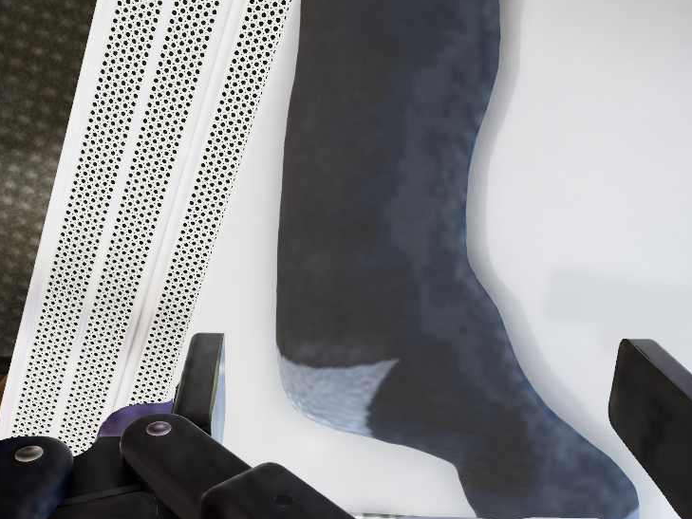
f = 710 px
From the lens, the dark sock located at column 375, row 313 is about 0.268 m away.
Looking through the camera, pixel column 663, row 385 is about 0.141 m away.
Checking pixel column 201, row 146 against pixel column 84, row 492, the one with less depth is pixel column 84, row 492.
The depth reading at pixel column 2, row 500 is 0.092 m.
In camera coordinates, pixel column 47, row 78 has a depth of 0.989 m.
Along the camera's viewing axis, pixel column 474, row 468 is 0.287 m out.
